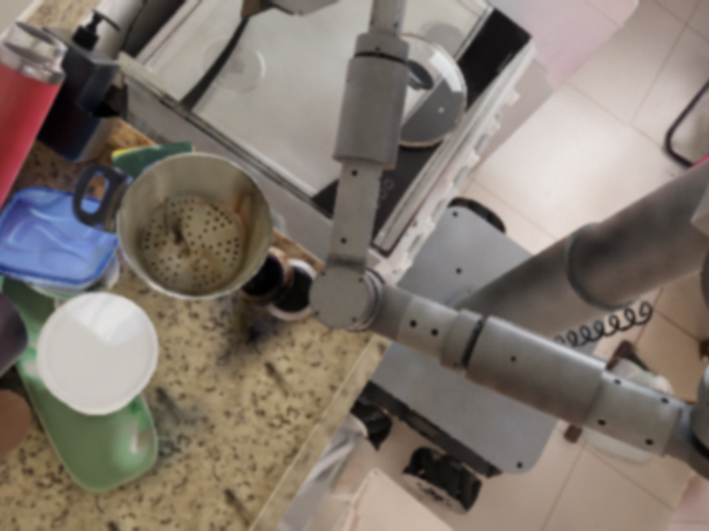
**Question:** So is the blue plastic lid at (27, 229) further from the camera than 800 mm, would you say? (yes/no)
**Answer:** yes

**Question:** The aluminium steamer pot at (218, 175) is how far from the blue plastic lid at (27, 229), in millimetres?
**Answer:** 242 mm

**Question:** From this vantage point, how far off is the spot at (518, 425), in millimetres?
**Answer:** 1900 mm

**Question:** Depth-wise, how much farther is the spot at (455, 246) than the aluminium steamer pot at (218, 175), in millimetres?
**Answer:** 930 mm

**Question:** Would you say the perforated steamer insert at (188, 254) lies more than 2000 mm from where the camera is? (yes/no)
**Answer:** no

